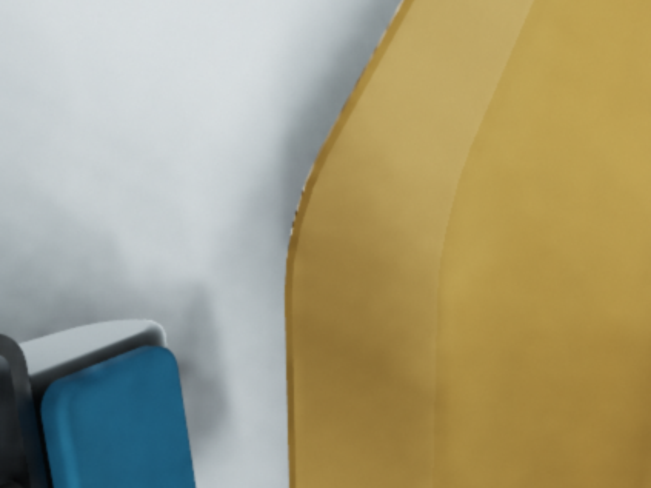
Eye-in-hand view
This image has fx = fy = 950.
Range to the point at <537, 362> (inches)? 4.5
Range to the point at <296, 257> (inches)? 3.9
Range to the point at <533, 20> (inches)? 3.9
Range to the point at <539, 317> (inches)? 4.5
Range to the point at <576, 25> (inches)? 4.1
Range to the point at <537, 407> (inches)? 4.6
